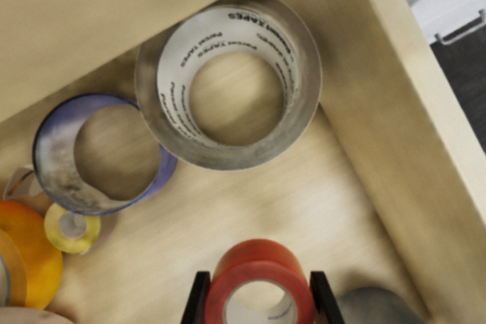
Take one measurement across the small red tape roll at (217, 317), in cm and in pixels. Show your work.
Physical size ≈ 4.7 cm
Edges: (209, 287), (309, 287)
Apparent size = 309 - 209 = 100 px
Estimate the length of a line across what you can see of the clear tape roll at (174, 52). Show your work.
Physical size ≈ 10.1 cm
Edges: (151, 132), (314, 41)
Apparent size = √((314 - 151)² + (132 - 41)²) = 187 px
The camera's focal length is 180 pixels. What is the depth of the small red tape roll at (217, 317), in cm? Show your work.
Depth = focal length · physical size / apparent size = 180 · 4.7 / 100 = 8.5 cm
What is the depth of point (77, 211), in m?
0.12
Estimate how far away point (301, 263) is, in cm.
15.1
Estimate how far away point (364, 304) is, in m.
0.14
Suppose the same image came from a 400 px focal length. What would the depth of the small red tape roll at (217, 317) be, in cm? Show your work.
Depth = focal length · physical size / apparent size = 400 · 4.7 / 100 = 18.8 cm
